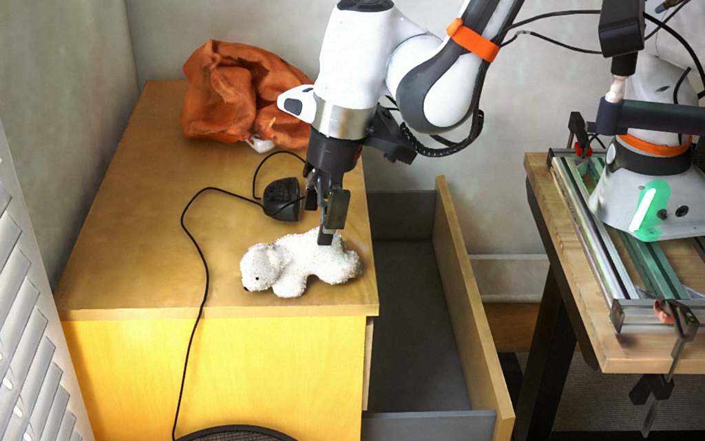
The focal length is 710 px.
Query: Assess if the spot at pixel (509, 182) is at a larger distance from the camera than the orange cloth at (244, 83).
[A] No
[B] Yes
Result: B
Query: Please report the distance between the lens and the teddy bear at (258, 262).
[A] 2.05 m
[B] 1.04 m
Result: B
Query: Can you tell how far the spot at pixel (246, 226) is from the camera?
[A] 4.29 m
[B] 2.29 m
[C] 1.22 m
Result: C
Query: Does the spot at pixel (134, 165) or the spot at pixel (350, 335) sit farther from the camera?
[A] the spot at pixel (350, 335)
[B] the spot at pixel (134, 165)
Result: B
